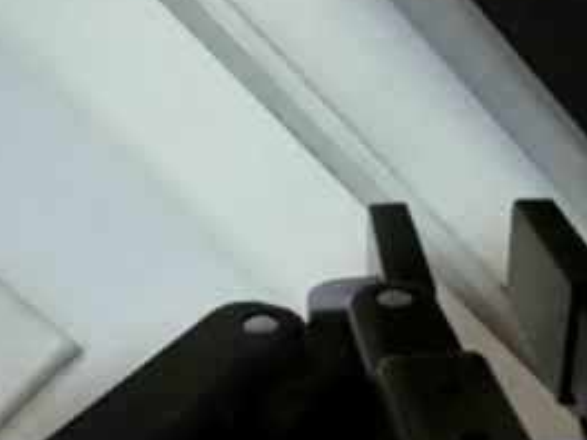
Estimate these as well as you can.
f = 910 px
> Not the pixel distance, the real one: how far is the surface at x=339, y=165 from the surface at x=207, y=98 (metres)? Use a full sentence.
The distance of the surface at x=339, y=165 from the surface at x=207, y=98 is about 0.042 m.
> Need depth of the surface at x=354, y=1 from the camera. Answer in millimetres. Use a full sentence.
The estimated depth of the surface at x=354, y=1 from the camera is 243 mm.
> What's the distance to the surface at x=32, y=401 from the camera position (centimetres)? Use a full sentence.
Along the camera's viewing axis, the surface at x=32, y=401 is 25.6 cm out.
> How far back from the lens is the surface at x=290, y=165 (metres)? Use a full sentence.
The distance between the lens and the surface at x=290, y=165 is 0.238 m.
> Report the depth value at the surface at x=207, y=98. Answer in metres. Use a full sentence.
The surface at x=207, y=98 sits 0.231 m from the camera.
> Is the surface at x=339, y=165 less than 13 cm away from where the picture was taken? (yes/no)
No
